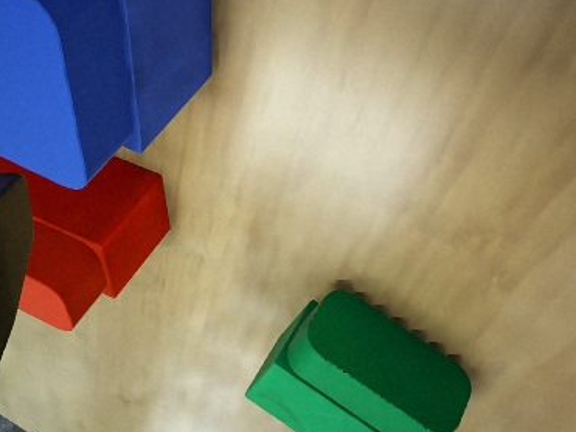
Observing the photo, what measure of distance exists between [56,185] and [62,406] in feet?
1.005

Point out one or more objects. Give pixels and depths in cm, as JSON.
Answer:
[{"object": "green block", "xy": [376, 362], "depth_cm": 26.3}]

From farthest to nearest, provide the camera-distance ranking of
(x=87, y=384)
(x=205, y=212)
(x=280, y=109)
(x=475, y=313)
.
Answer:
(x=87, y=384) > (x=205, y=212) > (x=475, y=313) > (x=280, y=109)

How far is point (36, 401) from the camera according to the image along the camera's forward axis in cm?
56.1

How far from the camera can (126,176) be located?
0.922ft

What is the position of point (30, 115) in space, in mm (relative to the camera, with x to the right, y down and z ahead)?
(-61, -24, 184)

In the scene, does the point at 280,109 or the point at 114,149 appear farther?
the point at 280,109

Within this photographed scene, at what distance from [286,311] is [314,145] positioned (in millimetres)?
95

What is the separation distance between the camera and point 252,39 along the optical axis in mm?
216

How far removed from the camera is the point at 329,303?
0.881ft

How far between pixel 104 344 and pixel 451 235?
0.248 m

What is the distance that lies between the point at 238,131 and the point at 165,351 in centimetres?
17.9

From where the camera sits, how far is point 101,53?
17.5 cm

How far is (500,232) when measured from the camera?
0.223m

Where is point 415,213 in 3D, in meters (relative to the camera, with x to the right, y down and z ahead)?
(0.038, -0.001, 0.234)

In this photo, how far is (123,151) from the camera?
0.932 feet

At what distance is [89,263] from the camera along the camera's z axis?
0.861ft

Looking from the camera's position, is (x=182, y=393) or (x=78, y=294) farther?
(x=182, y=393)
